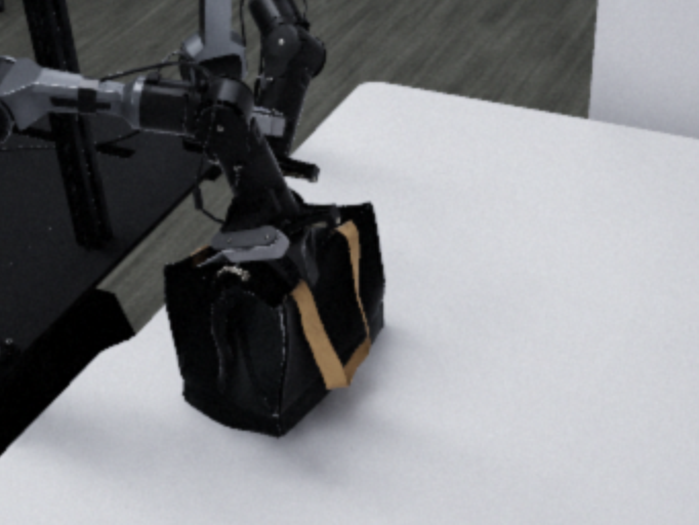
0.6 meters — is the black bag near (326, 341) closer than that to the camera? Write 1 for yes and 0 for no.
0
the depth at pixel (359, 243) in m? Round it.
Around 1.5 meters.
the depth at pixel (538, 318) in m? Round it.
Estimated at 1.6 meters.
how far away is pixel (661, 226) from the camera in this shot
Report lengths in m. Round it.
Somewhere near 1.7 meters.
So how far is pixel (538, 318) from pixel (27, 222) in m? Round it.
Roughly 0.8 meters.
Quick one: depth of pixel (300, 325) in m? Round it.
Pixel (300, 325) sits about 1.4 meters away.
